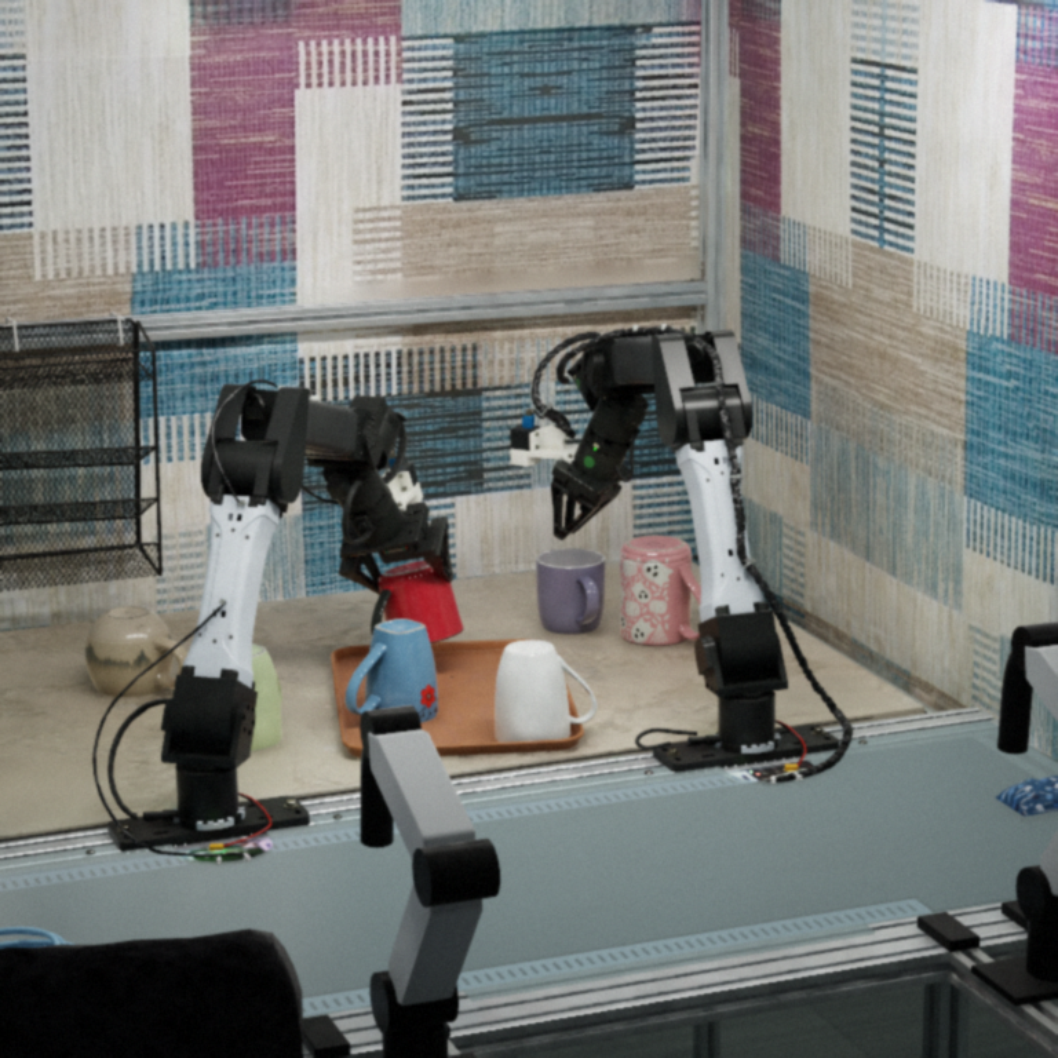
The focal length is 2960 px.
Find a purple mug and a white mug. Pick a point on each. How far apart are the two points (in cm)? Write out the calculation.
Purple mug: at (565, 609), depth: about 364.6 cm
White mug: at (535, 667), depth: about 323.1 cm
Offset across the image: about 6.4 cm
Depth offset = 364.6 - 323.1 = 41.5 cm
Total distance = sqrt(offset across the image^2 + depth offset^2) = sqrt(6.4^2 + 41.5^2) = 42.0 cm
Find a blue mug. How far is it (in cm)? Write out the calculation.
Pixel: (400, 675)
Edge pixels: (359, 664), (436, 673)
Size in the image = sqrt((436 - 359)^2 + (673 - 664)^2) = 78 px
Real size: about 9.1 cm
Depth = focal length * real size / size in the image = 2960 * 9.1 / 78 = 345.3 cm
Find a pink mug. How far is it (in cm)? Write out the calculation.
Pixel: (656, 564)
Edge pixels: (660, 536), (660, 646)
Size in the image = 646 - 536 = 110 px
Real size: about 13.8 cm
Depth = focal length * real size / size in the image = 2960 * 13.8 / 110 = 371.3 cm
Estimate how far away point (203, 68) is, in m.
3.64
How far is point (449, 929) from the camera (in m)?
2.31
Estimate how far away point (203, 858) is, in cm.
296.5
